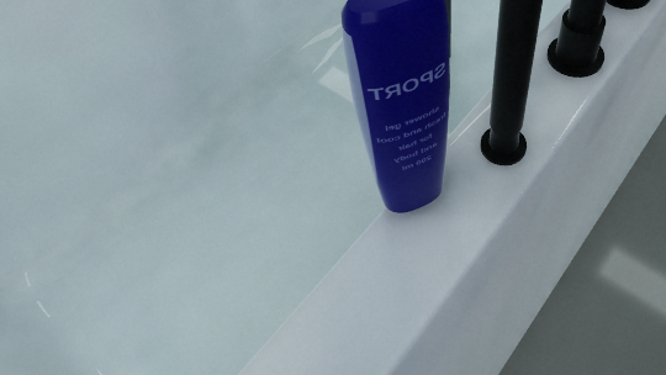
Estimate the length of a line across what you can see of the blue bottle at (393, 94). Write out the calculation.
Actual size ≈ 5.6 cm
Opposite edges: (352, 100), (450, 88)
Size in the image = √((450 - 352)² + (100 - 88)²) = 99 px
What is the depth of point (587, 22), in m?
0.442
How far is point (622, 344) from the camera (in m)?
0.884
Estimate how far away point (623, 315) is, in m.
0.911
